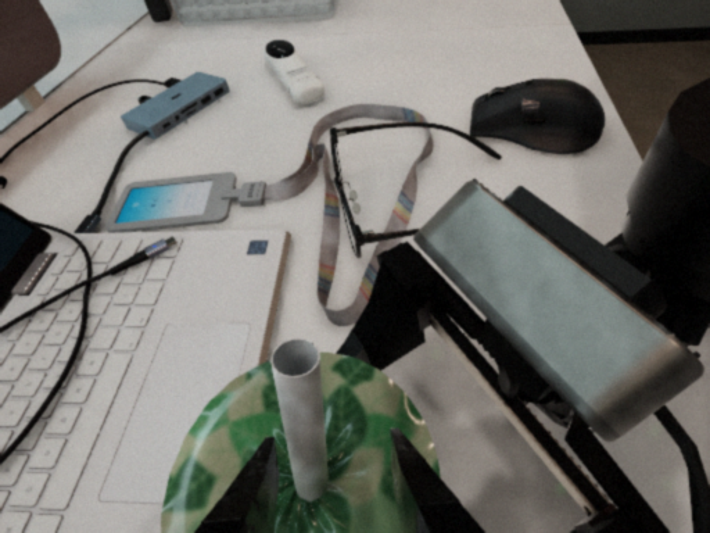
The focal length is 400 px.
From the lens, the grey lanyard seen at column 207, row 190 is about 0.39 m away.
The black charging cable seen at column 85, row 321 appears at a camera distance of 0.28 m.
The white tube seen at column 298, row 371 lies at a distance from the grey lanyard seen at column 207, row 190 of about 0.33 m.
